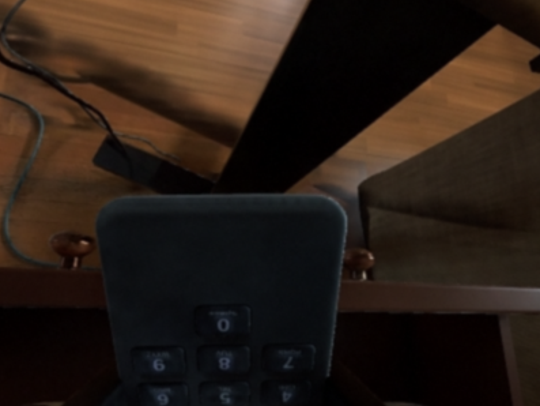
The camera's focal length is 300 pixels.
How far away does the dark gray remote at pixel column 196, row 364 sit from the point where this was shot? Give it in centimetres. 5.8
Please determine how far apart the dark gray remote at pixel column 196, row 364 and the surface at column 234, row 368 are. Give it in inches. 0.3
